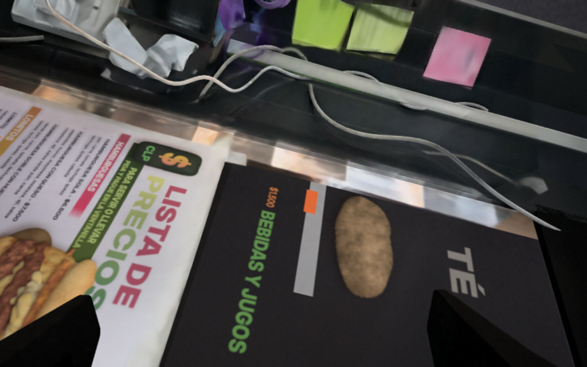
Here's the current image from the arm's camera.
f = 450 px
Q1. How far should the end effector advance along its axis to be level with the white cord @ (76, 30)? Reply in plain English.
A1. Roughly 15.3 inches.

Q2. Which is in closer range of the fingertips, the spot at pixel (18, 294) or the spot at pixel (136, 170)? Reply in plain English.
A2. It's the spot at pixel (18, 294).

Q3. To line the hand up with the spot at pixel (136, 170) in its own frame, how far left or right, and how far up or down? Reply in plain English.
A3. The in-plane displacement from the gripper axis to the spot at pixel (136, 170) amounts to 6.6 inches to the left and 5.5 inches down.

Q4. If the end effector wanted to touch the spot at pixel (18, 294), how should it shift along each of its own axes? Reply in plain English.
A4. The gripper should go 9.0 inches to the left, 7.1 inches down and 8.0 inches forward.

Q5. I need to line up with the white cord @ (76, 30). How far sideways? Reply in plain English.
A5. It's 8.4 inches to the left.

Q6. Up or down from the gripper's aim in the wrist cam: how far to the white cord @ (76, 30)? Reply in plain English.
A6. Offset is 0.3 inches up.

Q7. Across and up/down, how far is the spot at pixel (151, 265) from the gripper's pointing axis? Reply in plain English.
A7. Aligning the claw with the spot at pixel (151, 265) in the tool frame takes 5.0 inches to the left and 7.3 inches down.

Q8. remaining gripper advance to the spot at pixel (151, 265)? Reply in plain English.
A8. Looks like 9.8 inches.

